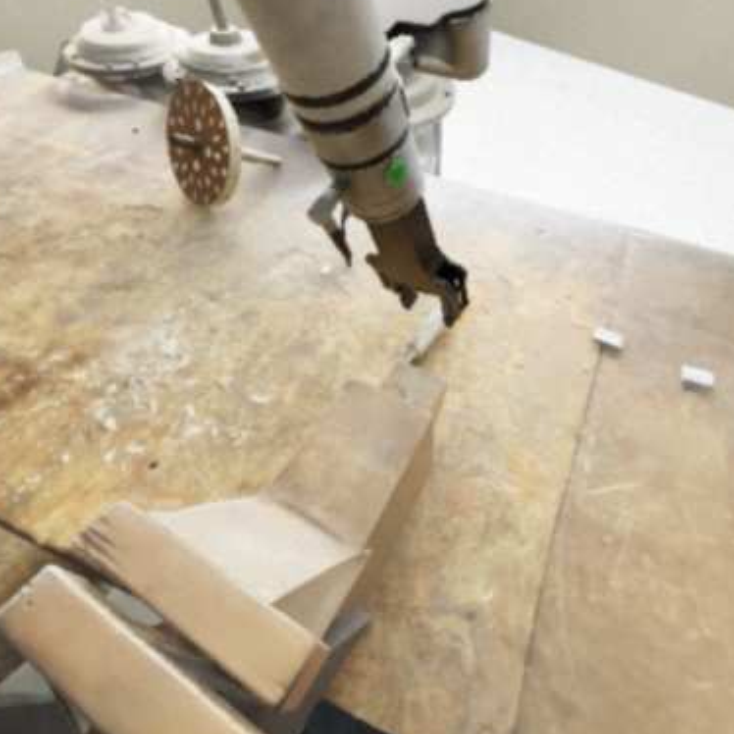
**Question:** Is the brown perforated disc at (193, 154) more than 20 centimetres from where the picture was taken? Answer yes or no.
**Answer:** Yes.

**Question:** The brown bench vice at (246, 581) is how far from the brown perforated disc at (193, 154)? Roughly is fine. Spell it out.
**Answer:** Fifty-two centimetres.

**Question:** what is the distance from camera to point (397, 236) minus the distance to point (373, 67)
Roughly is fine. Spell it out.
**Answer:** Ten centimetres.

